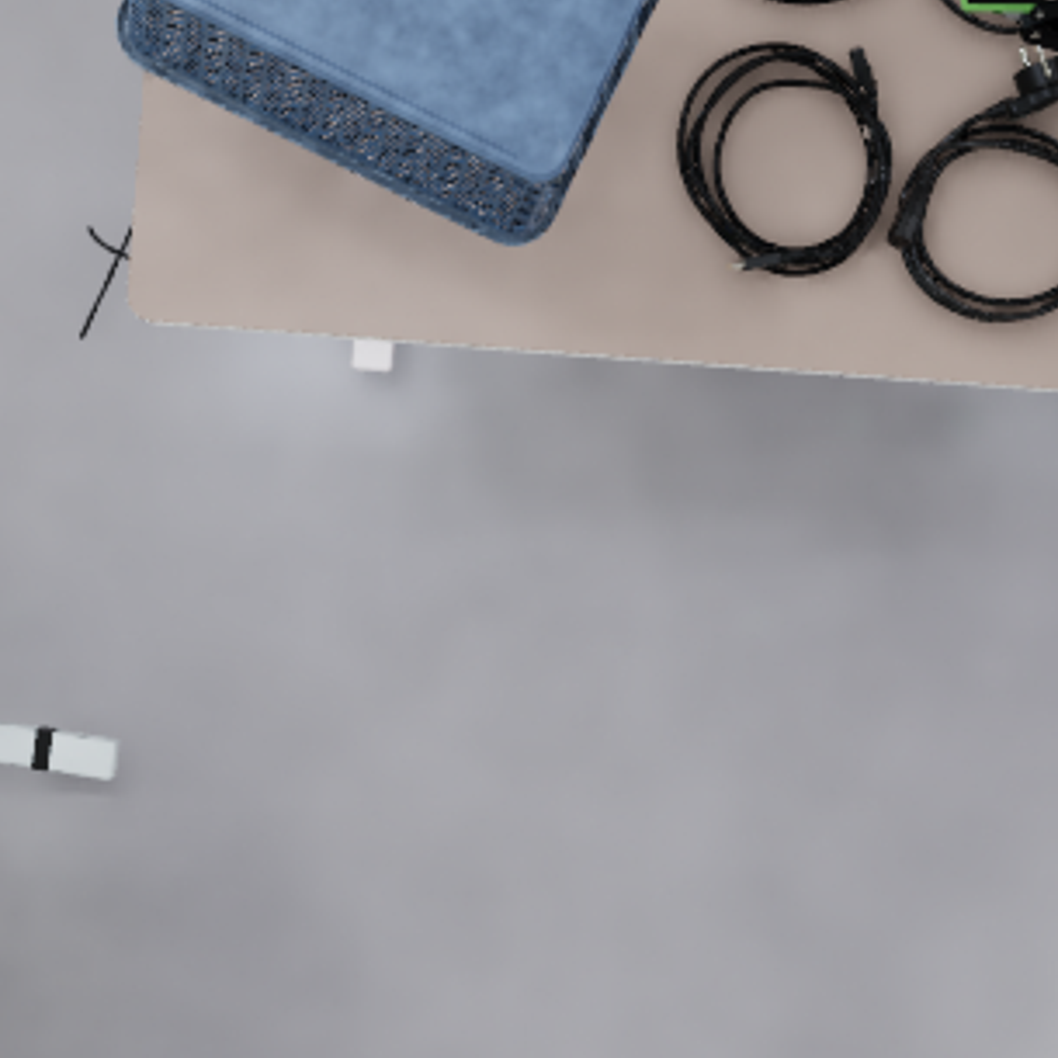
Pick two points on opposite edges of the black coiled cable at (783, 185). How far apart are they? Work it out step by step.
True span ~ 18.1 cm
Edges: (783, 42), (783, 277)
Span in the image = 277 - 42 = 235 px
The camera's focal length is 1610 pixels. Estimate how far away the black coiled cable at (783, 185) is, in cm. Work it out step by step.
Depth = focal length * true span / span in the image = 1610 * 18.1 / 235 = 124.0 cm
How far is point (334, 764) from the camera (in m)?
2.21
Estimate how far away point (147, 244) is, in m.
1.29
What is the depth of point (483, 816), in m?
2.19
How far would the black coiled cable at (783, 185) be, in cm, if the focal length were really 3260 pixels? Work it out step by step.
Depth = focal length * true span / span in the image = 3260 * 18.1 / 235 = 251.1 cm
